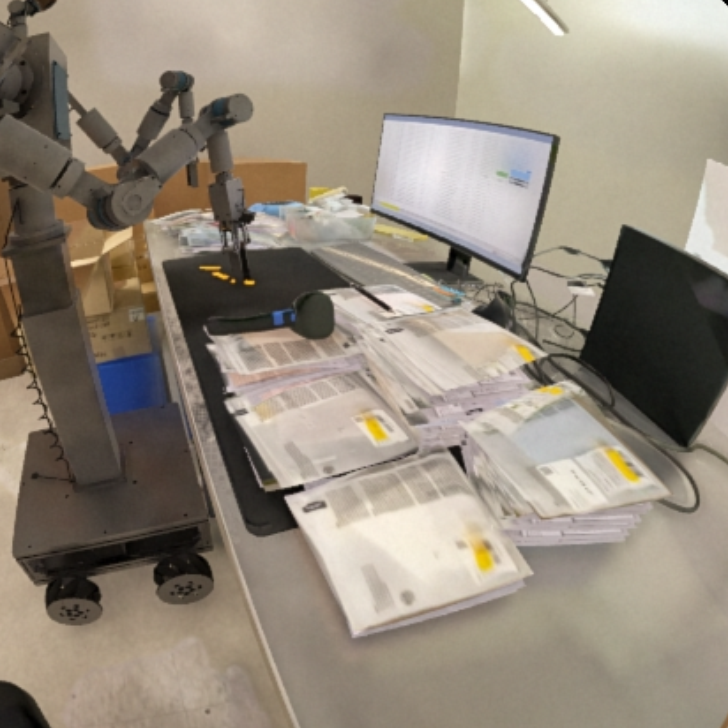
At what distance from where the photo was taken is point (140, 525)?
94.6 cm

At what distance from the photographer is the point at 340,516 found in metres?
0.37

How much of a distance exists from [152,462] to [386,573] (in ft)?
3.52

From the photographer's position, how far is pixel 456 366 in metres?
0.48

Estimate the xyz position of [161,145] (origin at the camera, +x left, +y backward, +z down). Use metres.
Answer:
(0.320, -0.608, -0.389)

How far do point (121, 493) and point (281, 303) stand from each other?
73.9cm

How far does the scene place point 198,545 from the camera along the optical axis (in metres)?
1.07

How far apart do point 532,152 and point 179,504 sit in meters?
1.22

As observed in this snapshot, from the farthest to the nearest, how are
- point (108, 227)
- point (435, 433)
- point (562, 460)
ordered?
point (108, 227), point (435, 433), point (562, 460)

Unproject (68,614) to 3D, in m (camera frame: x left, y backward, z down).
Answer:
(0.837, -0.848, 0.702)

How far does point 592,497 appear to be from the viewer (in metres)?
0.35

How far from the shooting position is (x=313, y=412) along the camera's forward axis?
1.593ft

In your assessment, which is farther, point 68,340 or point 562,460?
point 68,340

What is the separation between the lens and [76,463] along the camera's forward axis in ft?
3.17

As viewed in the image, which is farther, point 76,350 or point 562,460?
point 76,350

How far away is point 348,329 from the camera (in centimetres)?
63.2

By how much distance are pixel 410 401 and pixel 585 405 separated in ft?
0.71
